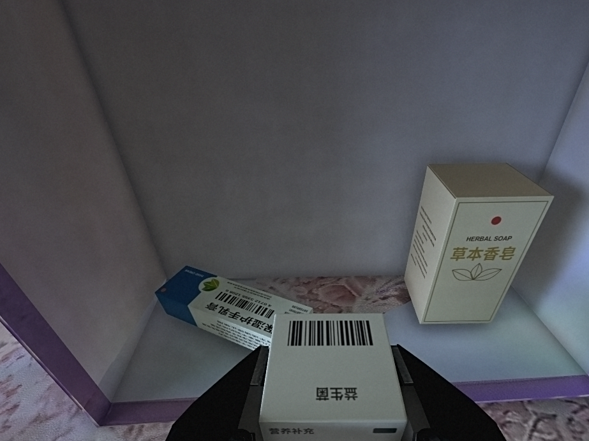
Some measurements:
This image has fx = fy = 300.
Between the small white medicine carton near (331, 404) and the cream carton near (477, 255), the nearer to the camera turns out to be the small white medicine carton.
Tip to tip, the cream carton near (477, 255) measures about 11 cm.
